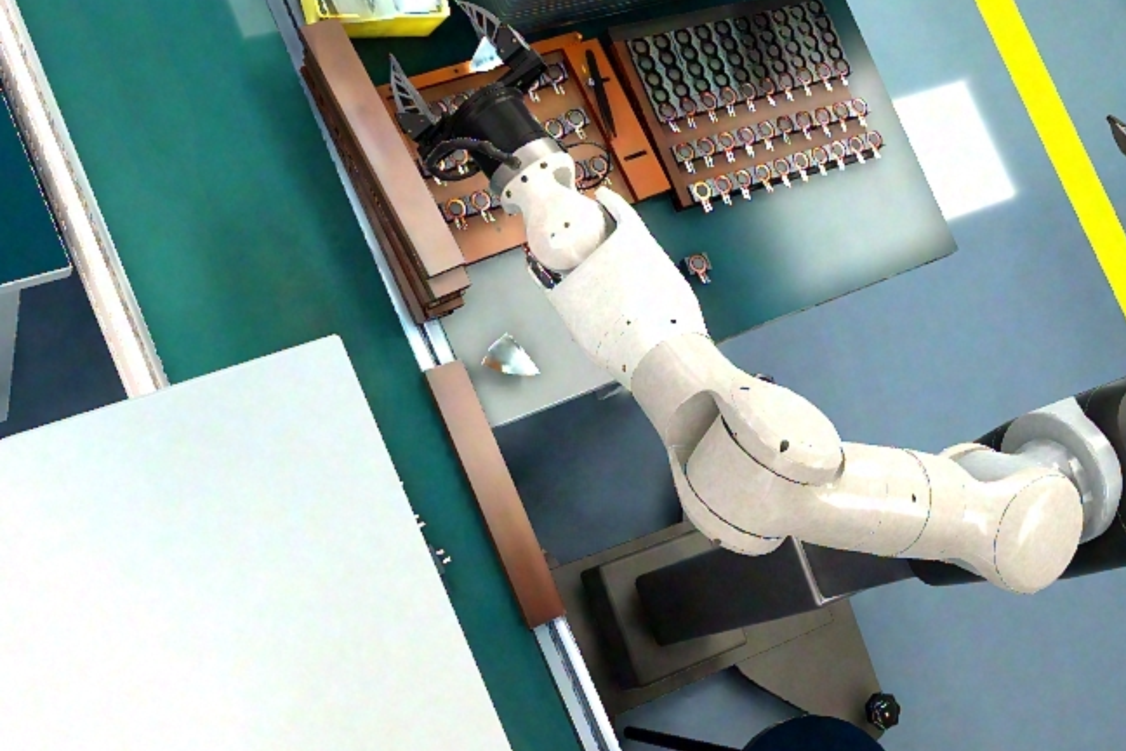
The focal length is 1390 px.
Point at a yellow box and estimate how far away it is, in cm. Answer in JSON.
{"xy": [381, 26], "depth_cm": 159.9}
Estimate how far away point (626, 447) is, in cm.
247.1
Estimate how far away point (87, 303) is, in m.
2.135
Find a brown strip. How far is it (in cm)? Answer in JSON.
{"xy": [468, 447], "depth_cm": 152.7}
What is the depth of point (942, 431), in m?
2.791
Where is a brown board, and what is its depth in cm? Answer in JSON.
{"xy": [402, 190], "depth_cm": 149.5}
